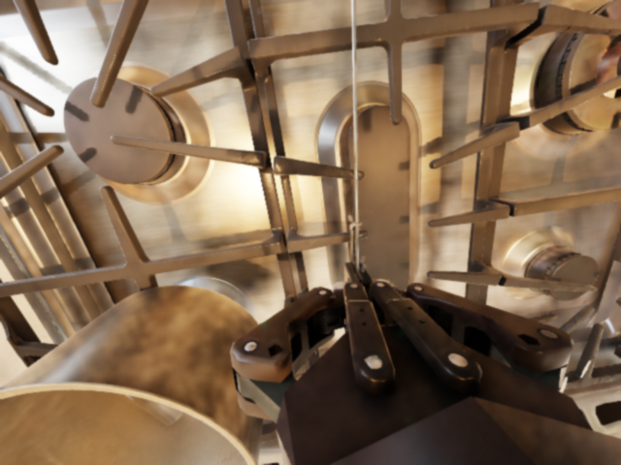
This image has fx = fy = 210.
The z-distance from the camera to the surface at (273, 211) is 20.9 cm.
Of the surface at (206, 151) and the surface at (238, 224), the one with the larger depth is the surface at (238, 224).
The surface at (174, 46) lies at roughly 20.4 cm from the camera.
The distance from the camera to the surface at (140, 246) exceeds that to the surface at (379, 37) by 3.7 cm.
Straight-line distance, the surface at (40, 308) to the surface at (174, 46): 31.3 cm.
